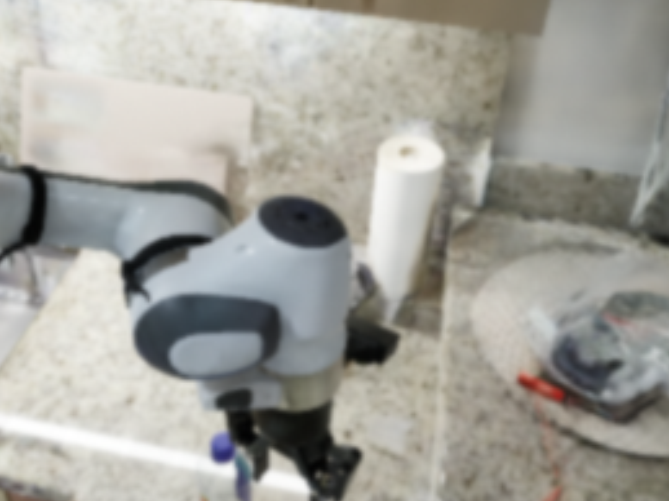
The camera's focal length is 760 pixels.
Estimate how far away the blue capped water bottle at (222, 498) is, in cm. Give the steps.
Physical size: about 6.5 cm
Edges: (199, 498), (252, 498)
Size in pixels = 252 - 199 = 53 px
Depth = focal length * physical size / size in pixels = 760 * 6.5 / 53 = 93.2 cm
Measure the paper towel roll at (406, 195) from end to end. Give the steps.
Physical size: about 28.3 cm
Edges: (395, 294), (413, 137)
Size in pixels = sqrt((413 - 395)^2 + (294 - 137)^2) = 158 px
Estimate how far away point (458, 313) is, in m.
1.181
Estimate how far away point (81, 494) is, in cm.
103.5
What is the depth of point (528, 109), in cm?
131.1
